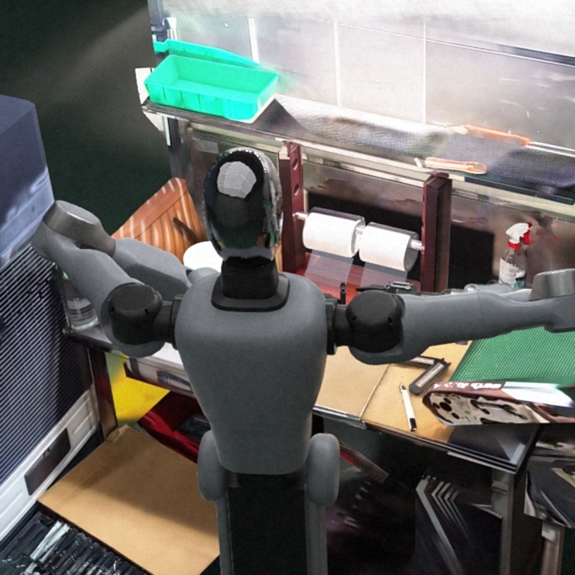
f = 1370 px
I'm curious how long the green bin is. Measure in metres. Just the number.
0.32
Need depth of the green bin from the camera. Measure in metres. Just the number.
3.26
